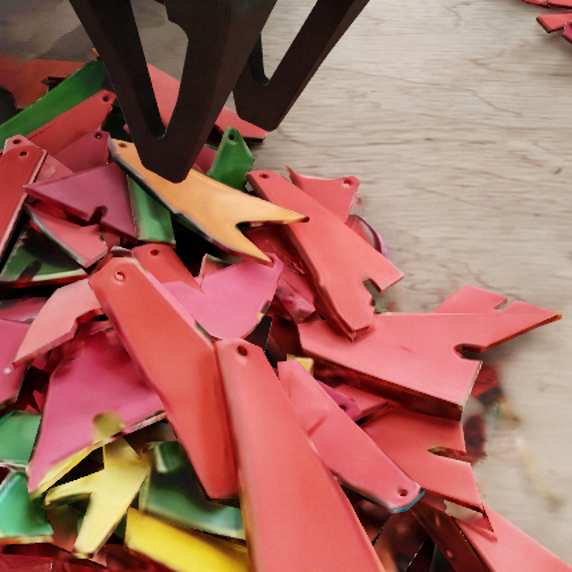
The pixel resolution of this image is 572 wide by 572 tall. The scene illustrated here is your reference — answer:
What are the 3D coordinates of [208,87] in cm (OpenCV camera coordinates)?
(-2.0, -5.1, 29.0)

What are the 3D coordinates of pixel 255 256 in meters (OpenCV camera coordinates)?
(-0.009, -0.009, 0.336)

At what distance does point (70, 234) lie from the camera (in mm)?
335

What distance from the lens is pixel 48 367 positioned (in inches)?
12.19

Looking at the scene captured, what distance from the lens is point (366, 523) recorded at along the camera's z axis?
0.299 meters

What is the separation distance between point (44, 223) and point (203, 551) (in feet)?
0.379

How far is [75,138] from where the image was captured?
0.388 meters

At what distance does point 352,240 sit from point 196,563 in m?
0.132

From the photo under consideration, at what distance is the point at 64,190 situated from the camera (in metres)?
0.347

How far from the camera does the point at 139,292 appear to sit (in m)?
0.287

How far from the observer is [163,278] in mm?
324

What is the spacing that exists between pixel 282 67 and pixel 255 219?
0.048 m

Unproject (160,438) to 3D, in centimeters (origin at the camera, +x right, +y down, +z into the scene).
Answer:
(-3.2, 3.9, 29.2)

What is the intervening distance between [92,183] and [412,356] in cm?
11.4

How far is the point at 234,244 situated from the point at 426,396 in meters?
0.071

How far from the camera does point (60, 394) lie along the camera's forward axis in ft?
0.929

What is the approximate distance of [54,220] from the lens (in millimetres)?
339

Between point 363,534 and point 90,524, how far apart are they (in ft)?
0.223
